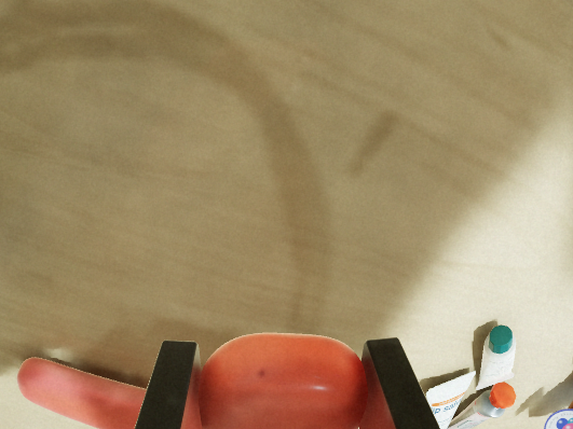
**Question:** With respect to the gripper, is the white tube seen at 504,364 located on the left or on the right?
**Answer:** right

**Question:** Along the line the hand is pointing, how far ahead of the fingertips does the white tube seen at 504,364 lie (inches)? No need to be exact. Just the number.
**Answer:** 2

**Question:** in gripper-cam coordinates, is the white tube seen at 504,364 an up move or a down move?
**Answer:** down

